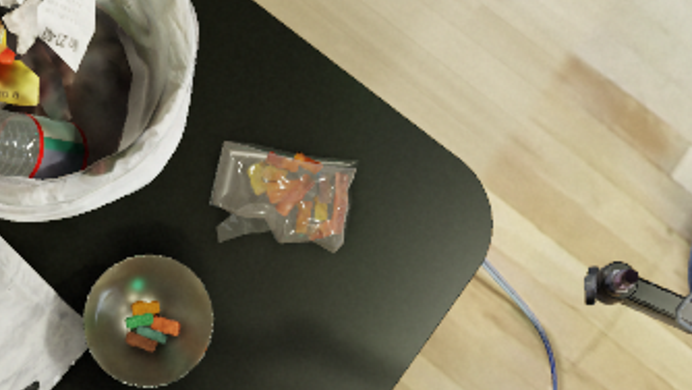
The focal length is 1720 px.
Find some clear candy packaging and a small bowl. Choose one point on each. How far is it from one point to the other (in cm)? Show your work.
Clear candy packaging: at (289, 179), depth ≈ 170.2 cm
Small bowl: at (185, 291), depth ≈ 165.6 cm
Difference in the image plane ≈ 14.2 cm
Depth difference = 170.2 − 165.6 = 4.6 cm
Distance = √(difference in the image plane² + depth difference²) = √(14.2² + 4.6²) = 14.9 cm
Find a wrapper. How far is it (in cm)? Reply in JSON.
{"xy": [17, 88], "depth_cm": 152.3}
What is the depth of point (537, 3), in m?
2.608
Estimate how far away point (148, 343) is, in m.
1.651
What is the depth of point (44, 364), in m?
1.640
